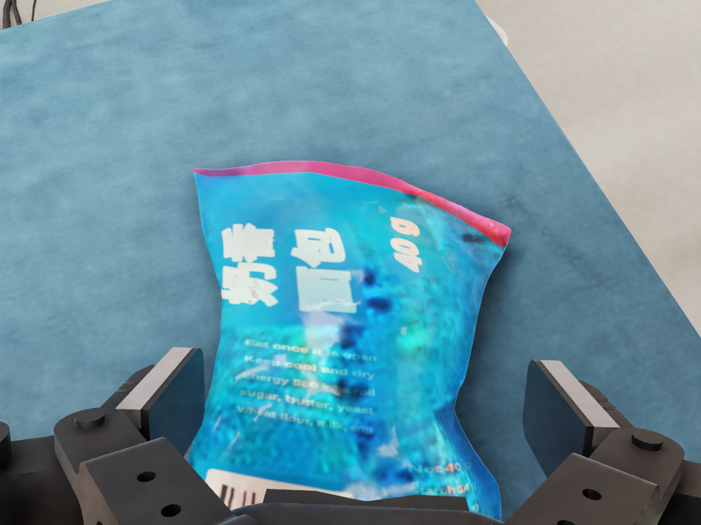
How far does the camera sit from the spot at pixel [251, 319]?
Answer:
About 177 mm from the camera.
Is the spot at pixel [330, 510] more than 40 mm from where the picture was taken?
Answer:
yes
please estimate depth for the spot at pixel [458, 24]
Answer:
268 mm from the camera.
